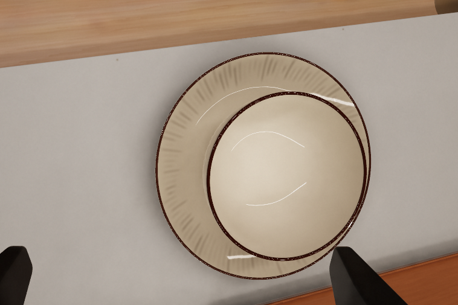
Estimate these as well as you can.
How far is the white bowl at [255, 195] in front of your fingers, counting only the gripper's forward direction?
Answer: Around 16.7 cm
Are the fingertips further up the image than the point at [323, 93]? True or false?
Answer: False
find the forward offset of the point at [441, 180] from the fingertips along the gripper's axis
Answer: Around 22.1 cm
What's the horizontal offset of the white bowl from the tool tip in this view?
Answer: 4.8 cm right
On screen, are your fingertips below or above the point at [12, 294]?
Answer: Above
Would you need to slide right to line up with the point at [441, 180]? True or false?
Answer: True
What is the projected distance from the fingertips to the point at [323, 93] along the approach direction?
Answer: Around 21.6 cm
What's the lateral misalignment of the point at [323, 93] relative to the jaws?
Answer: 10.5 cm right
